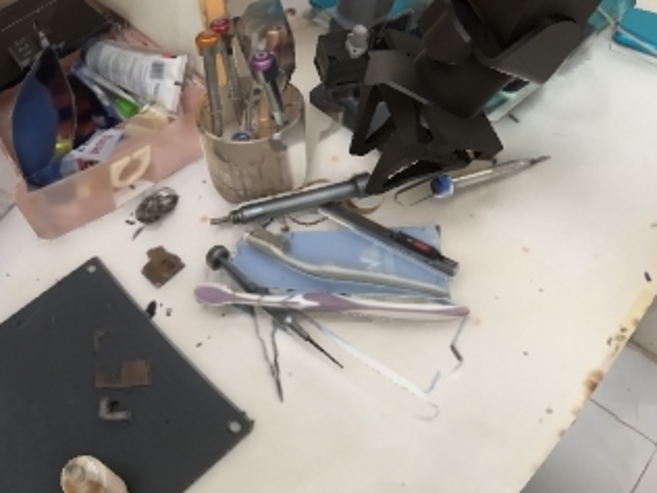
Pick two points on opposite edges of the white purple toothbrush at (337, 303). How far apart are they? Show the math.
Real size ≈ 18.8 cm
Edge pixels: (191, 291), (468, 314)
Size in the image = √((468 - 191)² + (314 - 291)²) = 278 px
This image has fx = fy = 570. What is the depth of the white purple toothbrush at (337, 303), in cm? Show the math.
Distance = focal length × real size / size in the image = 570 × 18.8 / 278 = 38.5 cm
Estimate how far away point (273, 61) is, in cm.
36.1
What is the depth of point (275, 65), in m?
0.363
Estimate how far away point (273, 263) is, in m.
0.408
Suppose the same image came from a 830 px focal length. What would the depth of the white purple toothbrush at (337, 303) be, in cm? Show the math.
Distance = focal length × real size / size in the image = 830 × 18.8 / 278 = 56.1 cm
